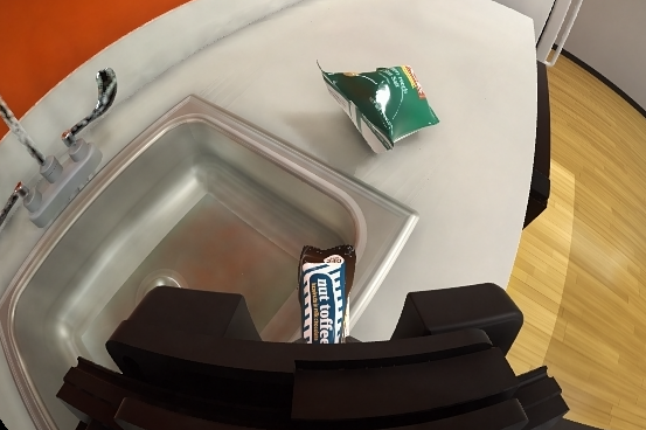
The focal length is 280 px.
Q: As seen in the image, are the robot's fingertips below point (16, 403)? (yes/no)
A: No.
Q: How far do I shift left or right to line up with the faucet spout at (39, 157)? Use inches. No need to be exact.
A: Measured sideways from the fingers, the position of the faucet spout at (39, 157) is 14 inches left.
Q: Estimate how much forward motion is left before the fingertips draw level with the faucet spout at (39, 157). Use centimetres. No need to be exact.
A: Looking down the gripper's axis, the fingertips are behind the faucet spout at (39, 157) by 12 centimetres.
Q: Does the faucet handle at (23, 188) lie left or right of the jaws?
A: To grasp the faucet handle at (23, 188), the jaws have to slide left.
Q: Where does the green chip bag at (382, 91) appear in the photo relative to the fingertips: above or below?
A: In the photo, the green chip bag at (382, 91) is above the fingertips.
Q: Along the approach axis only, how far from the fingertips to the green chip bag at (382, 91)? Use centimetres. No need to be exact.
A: The forward distance from the fingertips along the tool axis to the green chip bag at (382, 91) is 16 centimetres.
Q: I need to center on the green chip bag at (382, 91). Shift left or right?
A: The green chip bag at (382, 91) lies to the gripper's right.
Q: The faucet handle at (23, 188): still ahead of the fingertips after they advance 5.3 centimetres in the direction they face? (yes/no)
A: Yes
